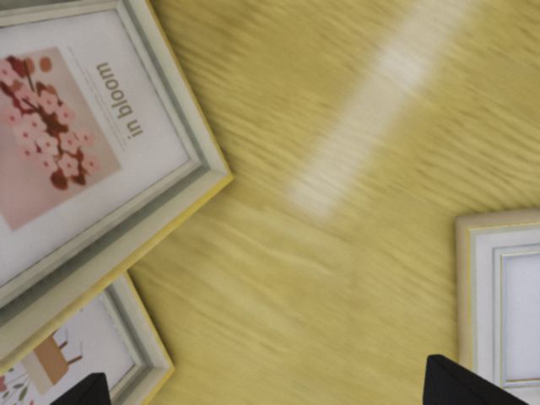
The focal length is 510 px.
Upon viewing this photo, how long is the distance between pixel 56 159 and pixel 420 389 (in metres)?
0.297

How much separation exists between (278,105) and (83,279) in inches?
6.38

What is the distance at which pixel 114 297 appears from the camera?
0.347m

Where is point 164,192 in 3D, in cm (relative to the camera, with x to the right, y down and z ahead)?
(-5.8, -0.5, 28.0)

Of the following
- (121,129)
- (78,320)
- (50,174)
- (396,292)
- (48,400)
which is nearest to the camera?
(50,174)

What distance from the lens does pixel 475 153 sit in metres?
0.322

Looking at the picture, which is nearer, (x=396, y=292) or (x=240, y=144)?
(x=240, y=144)

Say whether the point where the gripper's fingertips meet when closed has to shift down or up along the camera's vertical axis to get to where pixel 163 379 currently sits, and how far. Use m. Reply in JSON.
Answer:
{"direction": "down", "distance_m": 0.085}

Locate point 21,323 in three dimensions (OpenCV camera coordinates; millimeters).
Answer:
(-92, 45, 190)

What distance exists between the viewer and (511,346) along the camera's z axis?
1.135 ft

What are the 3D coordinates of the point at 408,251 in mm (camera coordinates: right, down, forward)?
(93, 33, 343)

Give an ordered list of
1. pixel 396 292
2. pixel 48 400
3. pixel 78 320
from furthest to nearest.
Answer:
pixel 396 292 > pixel 78 320 > pixel 48 400

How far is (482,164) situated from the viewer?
323mm

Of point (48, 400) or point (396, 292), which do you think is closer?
point (48, 400)

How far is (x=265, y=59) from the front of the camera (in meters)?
0.312

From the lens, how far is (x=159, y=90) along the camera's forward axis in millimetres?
296

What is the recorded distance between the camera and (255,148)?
329mm

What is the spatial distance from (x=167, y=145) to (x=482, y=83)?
7.53 inches

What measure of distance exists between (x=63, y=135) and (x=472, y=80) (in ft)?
0.765

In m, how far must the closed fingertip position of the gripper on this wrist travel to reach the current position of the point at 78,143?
0.170

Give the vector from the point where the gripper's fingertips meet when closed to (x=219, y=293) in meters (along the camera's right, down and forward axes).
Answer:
(-0.035, 0.024, 0.249)

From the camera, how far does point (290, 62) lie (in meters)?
0.311

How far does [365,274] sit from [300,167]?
0.087 metres

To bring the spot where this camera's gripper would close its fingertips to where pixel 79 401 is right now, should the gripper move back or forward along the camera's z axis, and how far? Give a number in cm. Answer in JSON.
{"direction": "back", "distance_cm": 2.0}

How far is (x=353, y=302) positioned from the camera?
1.172 feet

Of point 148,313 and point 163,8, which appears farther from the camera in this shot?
point 148,313

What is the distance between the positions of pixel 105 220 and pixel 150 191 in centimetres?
3.5
